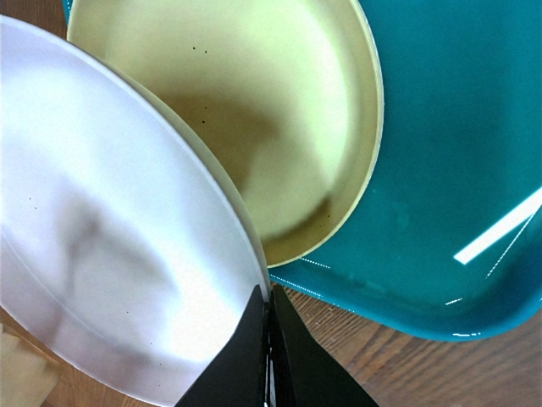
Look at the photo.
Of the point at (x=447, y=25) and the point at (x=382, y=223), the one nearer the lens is the point at (x=447, y=25).
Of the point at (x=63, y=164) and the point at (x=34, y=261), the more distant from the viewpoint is the point at (x=34, y=261).
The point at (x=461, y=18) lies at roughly 4.3 inches from the camera.
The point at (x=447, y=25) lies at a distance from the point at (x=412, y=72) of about 0.8 inches.
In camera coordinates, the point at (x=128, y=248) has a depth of 4.9 inches.
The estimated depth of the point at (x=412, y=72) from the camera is 4.8 inches.
